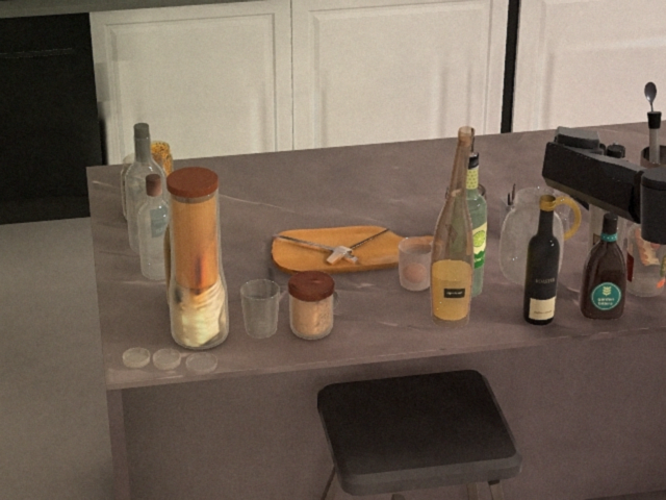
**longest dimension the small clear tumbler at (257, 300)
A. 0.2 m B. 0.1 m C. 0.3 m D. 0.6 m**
B

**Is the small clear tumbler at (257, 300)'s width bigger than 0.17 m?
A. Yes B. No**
B

